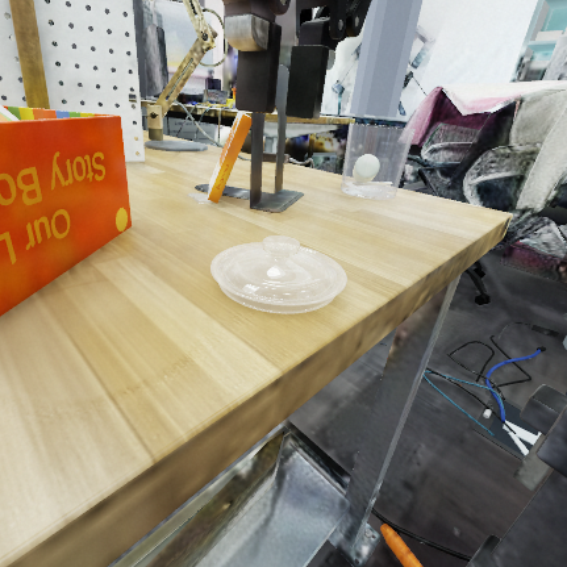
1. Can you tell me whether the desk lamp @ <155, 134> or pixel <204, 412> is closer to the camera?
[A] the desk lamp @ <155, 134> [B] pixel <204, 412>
B
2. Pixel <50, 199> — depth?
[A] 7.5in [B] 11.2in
A
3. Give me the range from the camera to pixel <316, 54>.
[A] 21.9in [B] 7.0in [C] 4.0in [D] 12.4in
B
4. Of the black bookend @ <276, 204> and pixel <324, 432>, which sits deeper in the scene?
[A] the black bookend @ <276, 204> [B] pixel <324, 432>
B
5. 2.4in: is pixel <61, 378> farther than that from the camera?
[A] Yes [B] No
A
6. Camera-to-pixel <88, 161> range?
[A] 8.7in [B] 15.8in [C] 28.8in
A
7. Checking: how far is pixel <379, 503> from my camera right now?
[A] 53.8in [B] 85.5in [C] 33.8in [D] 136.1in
C
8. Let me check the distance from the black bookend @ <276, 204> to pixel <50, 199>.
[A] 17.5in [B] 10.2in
B
